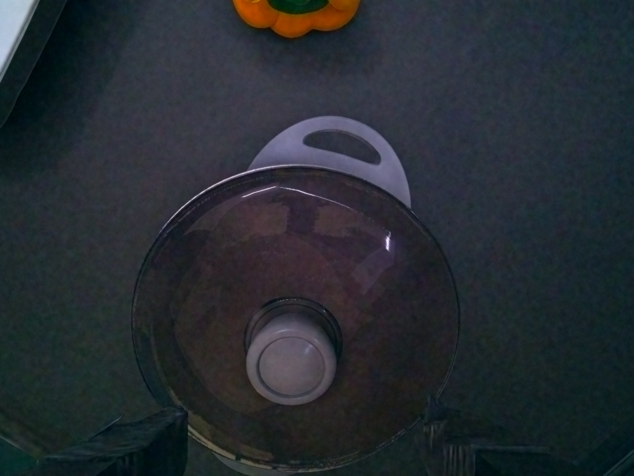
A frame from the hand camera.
Operator: From the camera, how far is the pot lid at (257, 326)?
Robot: About 12.9 cm
Operator: How far off is the pot lid at (257, 326) from the spot at pixel (72, 135)?
Robot: About 13.1 cm
Operator: The spot at pixel (75, 273) closer than 10 cm to the lens?
Robot: No
